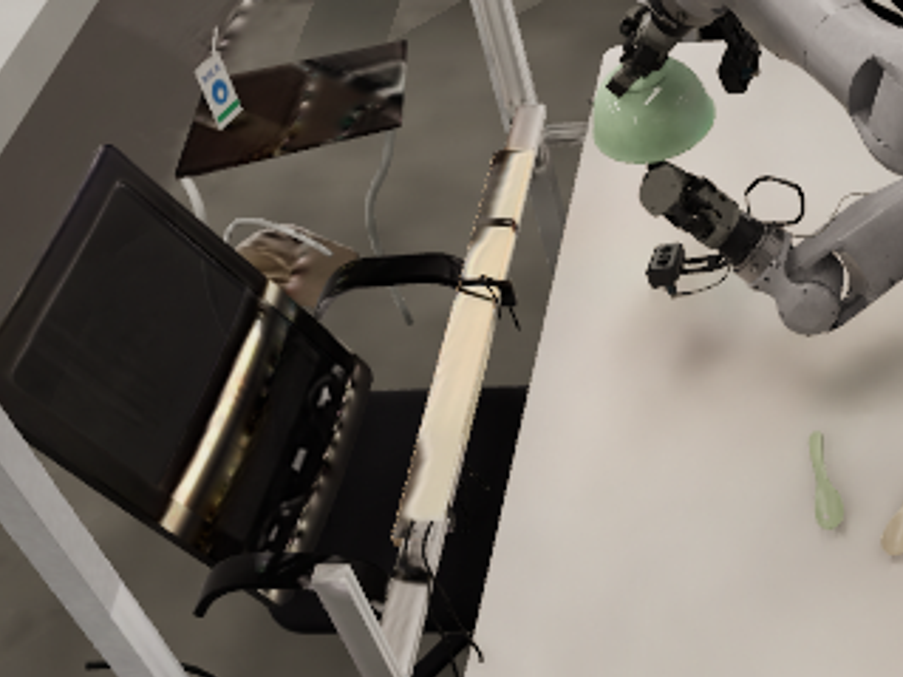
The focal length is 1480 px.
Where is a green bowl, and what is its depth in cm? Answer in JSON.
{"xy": [646, 134], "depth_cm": 171.6}
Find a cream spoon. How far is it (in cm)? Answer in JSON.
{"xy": [901, 519], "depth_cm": 177.0}
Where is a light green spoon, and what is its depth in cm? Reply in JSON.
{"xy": [827, 505], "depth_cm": 180.4}
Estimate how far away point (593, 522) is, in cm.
183.4
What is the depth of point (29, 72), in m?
1.05
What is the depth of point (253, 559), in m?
1.91
